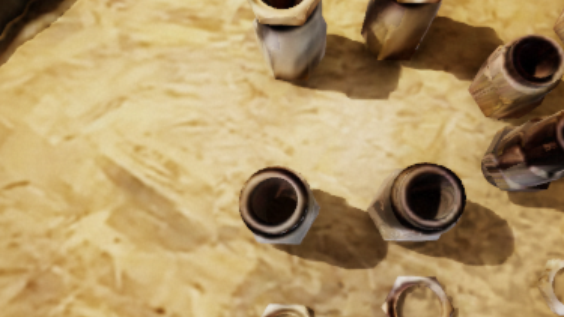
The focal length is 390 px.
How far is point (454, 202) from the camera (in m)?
0.125
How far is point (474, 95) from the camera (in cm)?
17.4
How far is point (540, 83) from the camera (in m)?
0.146
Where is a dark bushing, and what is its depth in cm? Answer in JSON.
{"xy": [531, 146], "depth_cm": 13.2}
